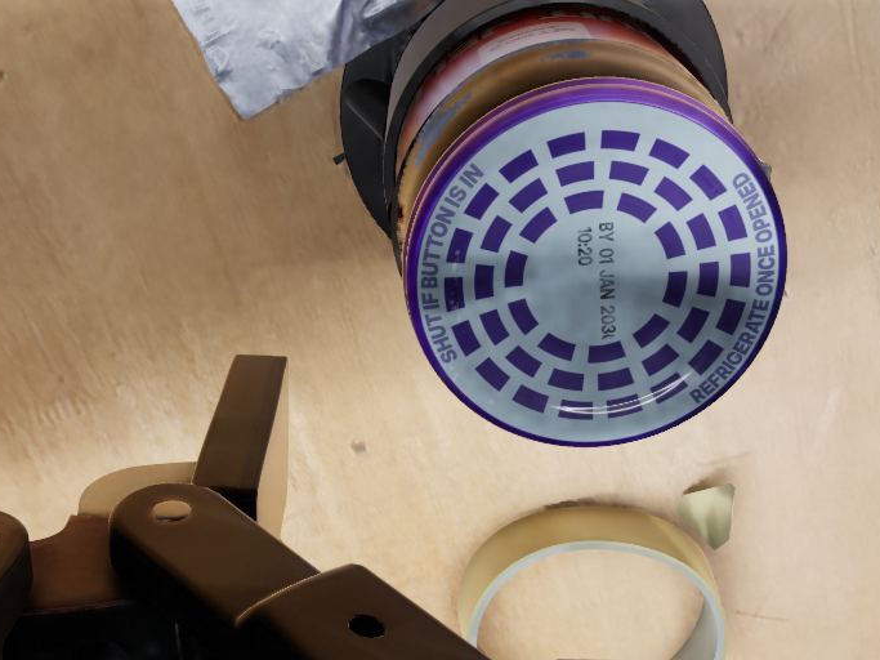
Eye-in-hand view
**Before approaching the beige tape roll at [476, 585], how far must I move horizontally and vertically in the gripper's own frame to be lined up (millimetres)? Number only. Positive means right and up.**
[-4, -140]

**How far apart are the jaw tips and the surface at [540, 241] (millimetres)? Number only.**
40

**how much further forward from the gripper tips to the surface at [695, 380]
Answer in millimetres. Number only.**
36

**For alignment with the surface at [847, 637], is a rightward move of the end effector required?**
Yes

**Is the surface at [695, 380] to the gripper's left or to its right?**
right

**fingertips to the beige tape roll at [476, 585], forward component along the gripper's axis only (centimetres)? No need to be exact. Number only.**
16

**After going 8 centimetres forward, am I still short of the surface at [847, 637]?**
Yes

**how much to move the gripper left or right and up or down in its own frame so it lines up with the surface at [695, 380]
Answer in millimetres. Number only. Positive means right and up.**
[26, -14]

